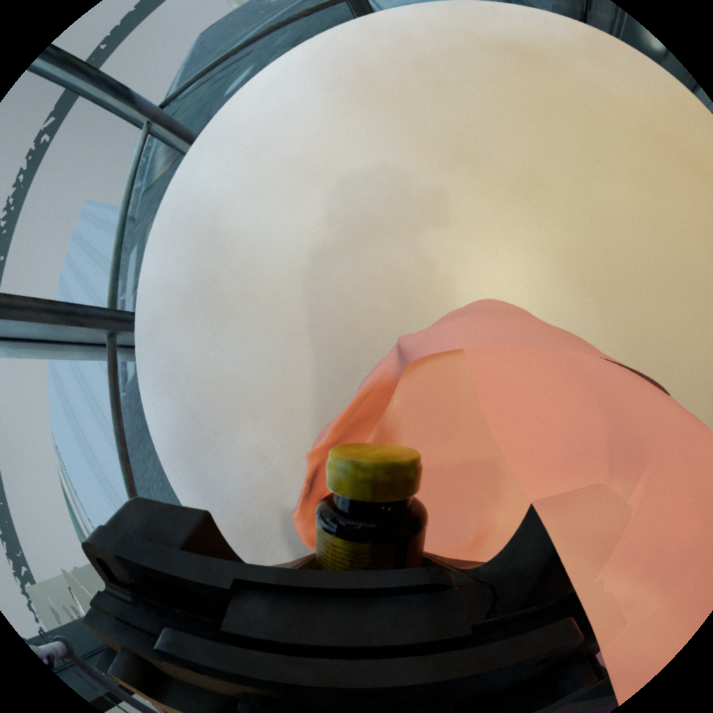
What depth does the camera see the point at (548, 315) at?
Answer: 19 cm
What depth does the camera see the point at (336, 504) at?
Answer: 11 cm
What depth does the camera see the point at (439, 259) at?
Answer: 22 cm
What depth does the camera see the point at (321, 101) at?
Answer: 27 cm
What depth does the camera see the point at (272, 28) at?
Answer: 54 cm
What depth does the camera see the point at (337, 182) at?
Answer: 26 cm
